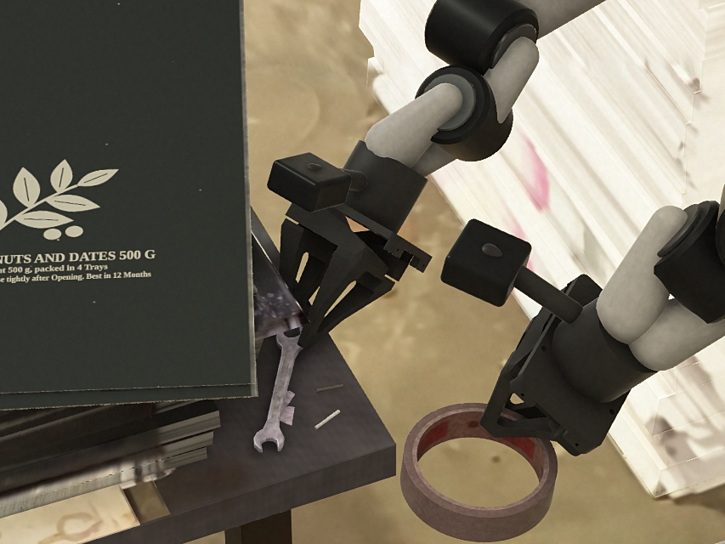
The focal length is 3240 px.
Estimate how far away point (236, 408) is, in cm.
225.1
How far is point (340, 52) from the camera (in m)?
3.77
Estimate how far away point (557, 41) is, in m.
3.18
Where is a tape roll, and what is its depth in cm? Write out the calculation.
Position in the image: (468, 526)
Edge pixels: (407, 436), (544, 515)
Size in pixels = √((544 − 407)² + (515 − 436)²) = 158 px
Real size ≈ 9.7 cm
Depth = focal length × real size / size in pixels = 3240 × 9.7 / 158 = 198.9 cm
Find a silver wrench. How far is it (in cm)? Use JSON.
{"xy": [281, 387], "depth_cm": 225.1}
